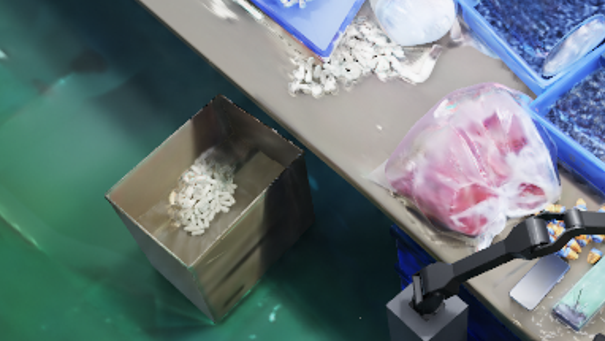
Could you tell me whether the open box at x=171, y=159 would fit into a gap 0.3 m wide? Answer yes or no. No
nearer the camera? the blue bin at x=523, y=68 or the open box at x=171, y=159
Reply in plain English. The blue bin sits closer.
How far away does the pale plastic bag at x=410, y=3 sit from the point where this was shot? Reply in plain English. 2.34 m, roughly.
